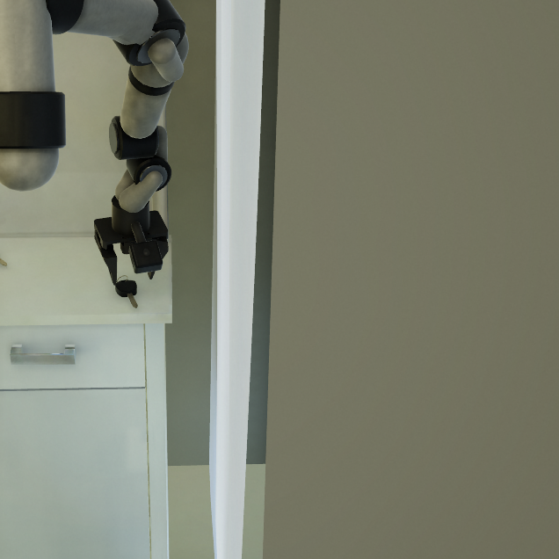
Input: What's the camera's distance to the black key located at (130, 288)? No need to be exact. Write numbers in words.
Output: two hundred fifteen centimetres
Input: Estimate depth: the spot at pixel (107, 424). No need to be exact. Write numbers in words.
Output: two hundred twenty-three centimetres
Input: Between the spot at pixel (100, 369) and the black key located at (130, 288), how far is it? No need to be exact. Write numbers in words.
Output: fourteen centimetres
